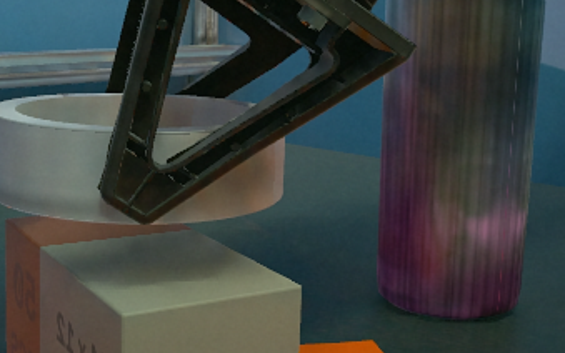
> Estimate how far from the lens the point at <435, 223> is. In cm, please. Answer in JSON.
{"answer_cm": 43.4}
> Straight-line distance, the point at <424, 278> to the point at <257, 247>? In cm, please. Answer in JSON.
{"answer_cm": 14.3}
> Checking: how far is the point at <424, 278> from my camera right now? In cm, please. Answer in JSON.
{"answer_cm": 44.1}
